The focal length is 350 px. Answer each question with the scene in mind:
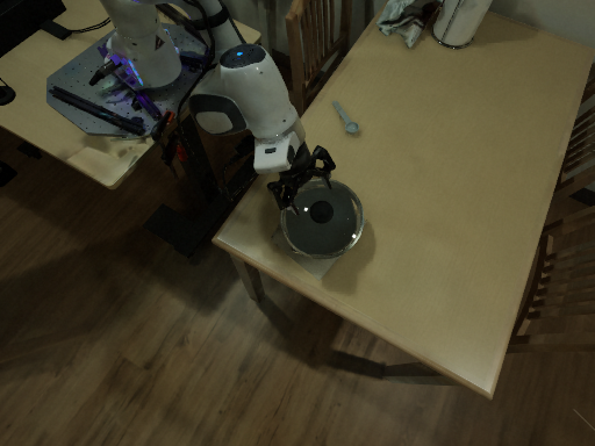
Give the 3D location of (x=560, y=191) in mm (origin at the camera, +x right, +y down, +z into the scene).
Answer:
(948, -115, 1246)

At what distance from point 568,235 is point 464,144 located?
1.20m

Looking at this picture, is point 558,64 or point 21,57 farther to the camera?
point 558,64

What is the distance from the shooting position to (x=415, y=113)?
1.10 meters

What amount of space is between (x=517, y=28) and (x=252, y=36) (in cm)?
98.1

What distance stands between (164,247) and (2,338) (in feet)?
2.51

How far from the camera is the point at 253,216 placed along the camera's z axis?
0.94 metres

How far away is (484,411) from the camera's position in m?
1.45

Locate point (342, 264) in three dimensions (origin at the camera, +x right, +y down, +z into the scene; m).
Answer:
(0.115, 0.106, 0.889)

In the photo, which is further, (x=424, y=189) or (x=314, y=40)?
(x=314, y=40)

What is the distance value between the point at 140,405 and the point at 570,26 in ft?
7.33

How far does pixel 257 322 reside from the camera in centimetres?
157.2

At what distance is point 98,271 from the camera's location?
5.413 ft

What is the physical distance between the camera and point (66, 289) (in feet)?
5.28

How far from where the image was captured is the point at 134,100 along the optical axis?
3.171ft

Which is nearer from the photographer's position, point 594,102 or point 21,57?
point 21,57

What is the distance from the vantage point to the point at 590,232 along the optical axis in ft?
5.91
